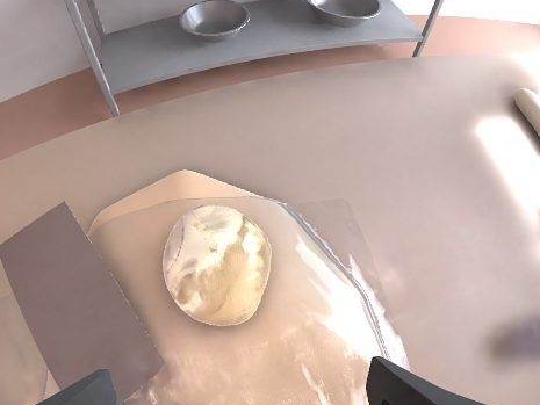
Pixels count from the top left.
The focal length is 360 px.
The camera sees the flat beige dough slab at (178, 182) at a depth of 323mm.
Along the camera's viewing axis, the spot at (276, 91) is 432mm out.
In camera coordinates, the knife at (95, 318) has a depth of 232mm.
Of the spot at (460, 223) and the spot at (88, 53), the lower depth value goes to the spot at (460, 223).
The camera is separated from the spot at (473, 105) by 455mm.
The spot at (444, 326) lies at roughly 307mm from the camera.
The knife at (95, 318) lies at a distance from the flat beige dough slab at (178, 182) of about 145mm.
